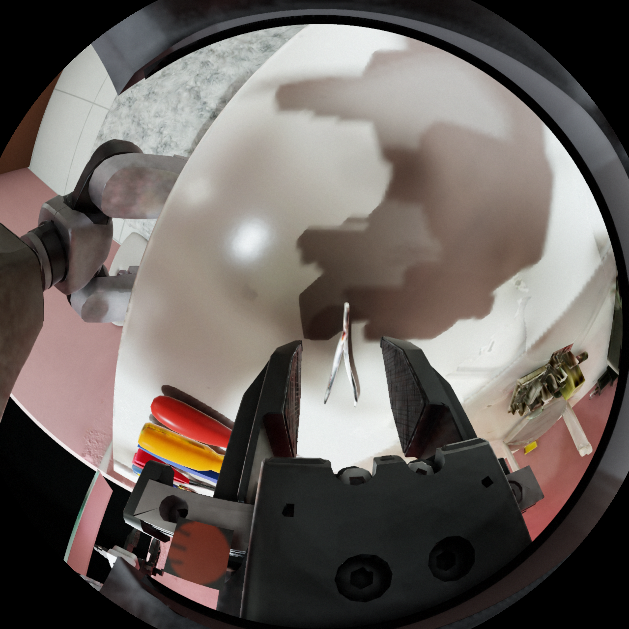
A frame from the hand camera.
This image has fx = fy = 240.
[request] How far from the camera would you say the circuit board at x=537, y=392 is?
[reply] 14 cm
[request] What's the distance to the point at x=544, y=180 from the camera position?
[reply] 7 cm
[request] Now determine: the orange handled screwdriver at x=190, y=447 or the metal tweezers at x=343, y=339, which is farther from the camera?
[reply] the orange handled screwdriver
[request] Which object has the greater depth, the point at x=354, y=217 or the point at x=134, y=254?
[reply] the point at x=134, y=254
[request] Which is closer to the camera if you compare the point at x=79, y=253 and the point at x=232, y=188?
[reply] the point at x=232, y=188
